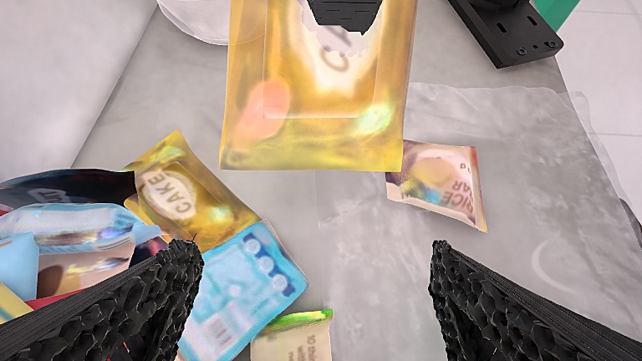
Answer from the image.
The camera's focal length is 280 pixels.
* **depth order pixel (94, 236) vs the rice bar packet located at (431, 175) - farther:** The rice bar packet located at (431, 175).
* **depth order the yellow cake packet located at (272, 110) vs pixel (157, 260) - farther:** The yellow cake packet located at (272, 110).
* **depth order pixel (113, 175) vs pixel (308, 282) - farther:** Pixel (308, 282).
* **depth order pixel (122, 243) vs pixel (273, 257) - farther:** Pixel (273, 257).
